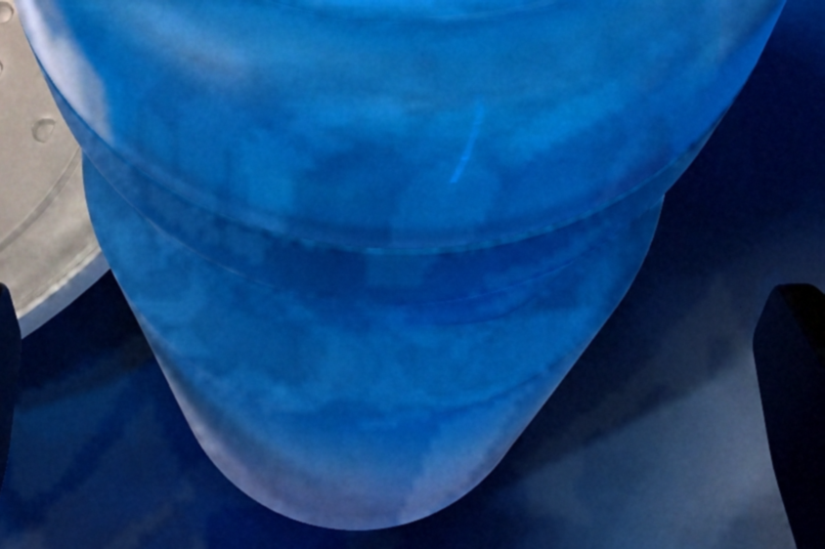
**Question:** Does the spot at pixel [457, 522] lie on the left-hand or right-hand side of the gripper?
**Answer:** right

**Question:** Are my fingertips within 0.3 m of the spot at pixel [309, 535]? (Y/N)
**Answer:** Y

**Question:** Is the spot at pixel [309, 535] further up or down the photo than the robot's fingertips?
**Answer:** down

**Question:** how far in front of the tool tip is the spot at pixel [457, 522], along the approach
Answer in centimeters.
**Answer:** 4.4 cm

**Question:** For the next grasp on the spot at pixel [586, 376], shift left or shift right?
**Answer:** right

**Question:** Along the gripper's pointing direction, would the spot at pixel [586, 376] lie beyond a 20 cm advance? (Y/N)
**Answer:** N

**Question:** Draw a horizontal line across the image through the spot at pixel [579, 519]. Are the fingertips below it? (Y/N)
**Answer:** N

